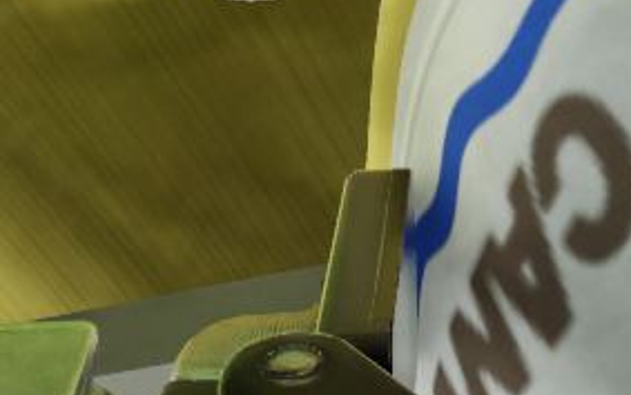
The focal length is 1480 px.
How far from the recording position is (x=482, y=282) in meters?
0.145

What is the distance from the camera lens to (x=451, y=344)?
15.3cm

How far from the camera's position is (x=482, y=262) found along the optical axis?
0.474 ft

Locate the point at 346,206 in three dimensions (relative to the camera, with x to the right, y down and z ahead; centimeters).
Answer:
(0.3, 0.1, 14.6)

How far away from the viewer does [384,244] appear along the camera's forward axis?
13.7 cm

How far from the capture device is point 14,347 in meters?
0.113

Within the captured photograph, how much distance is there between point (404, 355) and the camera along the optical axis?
0.137 meters

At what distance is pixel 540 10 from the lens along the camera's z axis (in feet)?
0.431

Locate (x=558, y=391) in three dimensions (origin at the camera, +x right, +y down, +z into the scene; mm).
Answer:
(23, 18, 139)

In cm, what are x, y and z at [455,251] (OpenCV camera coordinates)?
(1.4, 0.5, 14.9)

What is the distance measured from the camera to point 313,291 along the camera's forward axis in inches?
9.01

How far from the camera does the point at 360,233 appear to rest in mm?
140
